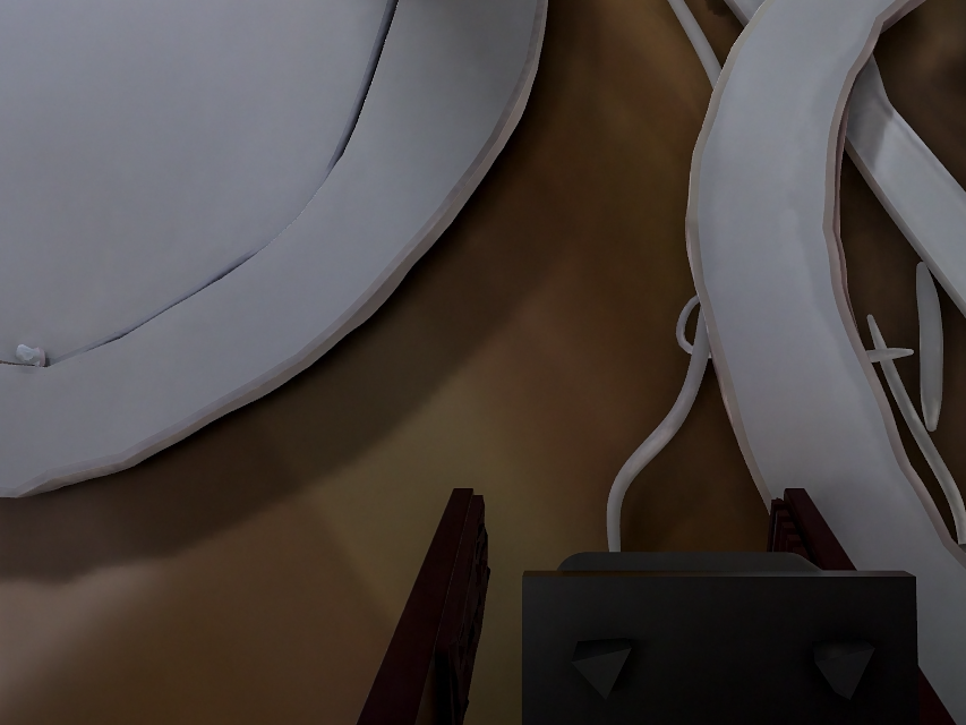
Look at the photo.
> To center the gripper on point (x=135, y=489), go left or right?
Left
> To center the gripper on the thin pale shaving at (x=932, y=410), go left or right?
Right
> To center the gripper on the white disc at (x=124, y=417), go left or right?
Left
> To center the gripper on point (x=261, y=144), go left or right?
Left
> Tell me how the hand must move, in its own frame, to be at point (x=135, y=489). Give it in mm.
124 millimetres left, 14 millimetres down, 44 millimetres forward
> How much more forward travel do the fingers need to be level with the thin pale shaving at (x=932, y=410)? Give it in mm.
About 47 millimetres
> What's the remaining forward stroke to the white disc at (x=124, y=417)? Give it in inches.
About 1.7 inches
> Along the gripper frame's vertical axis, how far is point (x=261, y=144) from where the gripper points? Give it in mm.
68 millimetres up
